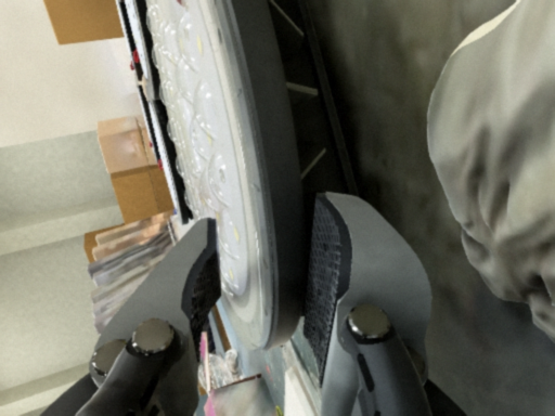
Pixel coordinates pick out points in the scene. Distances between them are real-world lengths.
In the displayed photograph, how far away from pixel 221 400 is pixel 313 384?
0.748 feet

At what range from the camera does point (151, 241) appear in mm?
1536

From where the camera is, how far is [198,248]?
0.355ft

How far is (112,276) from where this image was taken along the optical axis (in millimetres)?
1497

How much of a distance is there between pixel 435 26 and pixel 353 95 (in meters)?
0.044

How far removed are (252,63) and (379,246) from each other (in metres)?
0.050

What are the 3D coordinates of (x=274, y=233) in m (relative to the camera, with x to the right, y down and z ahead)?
(-0.001, 0.007, 0.104)

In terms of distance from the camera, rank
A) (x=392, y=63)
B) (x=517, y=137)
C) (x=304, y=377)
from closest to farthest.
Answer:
(x=517, y=137) < (x=392, y=63) < (x=304, y=377)

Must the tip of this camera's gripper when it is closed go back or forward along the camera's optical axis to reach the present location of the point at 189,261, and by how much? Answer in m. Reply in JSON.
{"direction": "back", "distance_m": 0.026}

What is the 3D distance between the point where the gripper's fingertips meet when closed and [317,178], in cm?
2.9

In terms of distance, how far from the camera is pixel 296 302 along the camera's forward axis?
0.122 meters

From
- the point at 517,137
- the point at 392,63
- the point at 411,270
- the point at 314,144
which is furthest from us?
the point at 314,144

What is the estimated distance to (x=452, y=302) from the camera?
11.6 centimetres

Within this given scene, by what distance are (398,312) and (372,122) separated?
68mm

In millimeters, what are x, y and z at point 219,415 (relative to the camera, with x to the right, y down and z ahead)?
(-66, 235, 453)

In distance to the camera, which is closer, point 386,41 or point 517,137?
point 517,137

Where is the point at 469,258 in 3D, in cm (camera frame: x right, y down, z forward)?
(4.5, 1.2, 9.3)

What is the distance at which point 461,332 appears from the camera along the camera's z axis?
0.115 meters

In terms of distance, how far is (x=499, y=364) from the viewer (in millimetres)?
104

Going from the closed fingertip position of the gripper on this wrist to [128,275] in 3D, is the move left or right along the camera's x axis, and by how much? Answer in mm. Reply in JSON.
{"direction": "left", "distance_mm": 530}

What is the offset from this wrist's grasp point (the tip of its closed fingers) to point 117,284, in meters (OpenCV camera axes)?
(-0.562, 0.265, 1.289)

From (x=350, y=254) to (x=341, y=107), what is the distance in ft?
0.259

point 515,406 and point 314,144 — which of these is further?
point 314,144

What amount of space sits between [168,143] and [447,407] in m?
0.445

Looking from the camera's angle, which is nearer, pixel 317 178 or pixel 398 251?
pixel 398 251

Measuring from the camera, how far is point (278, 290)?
11.5 centimetres

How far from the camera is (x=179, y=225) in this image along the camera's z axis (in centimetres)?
73.1
